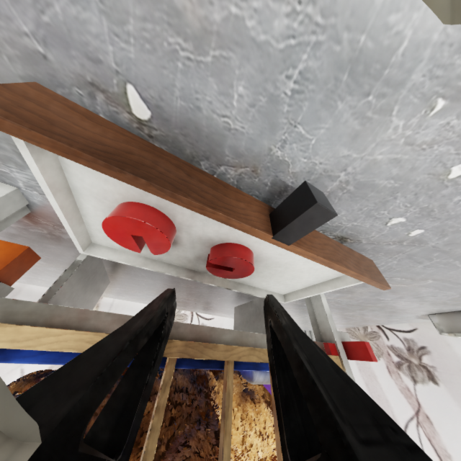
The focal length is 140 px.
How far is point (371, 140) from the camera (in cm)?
7.3
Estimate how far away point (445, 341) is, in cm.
35.4
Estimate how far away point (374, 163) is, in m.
0.081
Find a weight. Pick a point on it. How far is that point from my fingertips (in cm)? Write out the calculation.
Where the fingertips would meet: at (220, 300), depth ≈ 9.7 cm
Weight: at (240, 260), depth ≈ 11.2 cm
Ahead = object depth - fingertip depth = 11.2 - 9.7 = 1.5 cm
Right of the fingertips ≈ 1.5 cm
Down from the fingertips ≈ -2.4 cm
Straight-line distance = √(ahead² + right² + down²) = √(1.5² + 1.5² + (-2.4)²) = 3.2 cm
